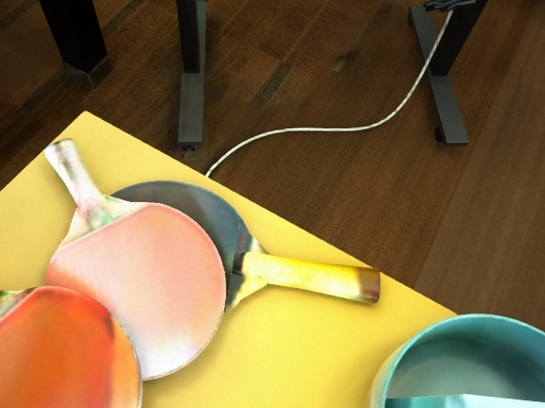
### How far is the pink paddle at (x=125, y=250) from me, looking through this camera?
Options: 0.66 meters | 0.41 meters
0.41 meters

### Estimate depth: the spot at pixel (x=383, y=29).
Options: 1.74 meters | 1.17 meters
1.74 meters

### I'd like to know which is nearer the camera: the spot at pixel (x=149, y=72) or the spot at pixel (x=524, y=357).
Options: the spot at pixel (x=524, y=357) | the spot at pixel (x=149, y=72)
the spot at pixel (x=524, y=357)

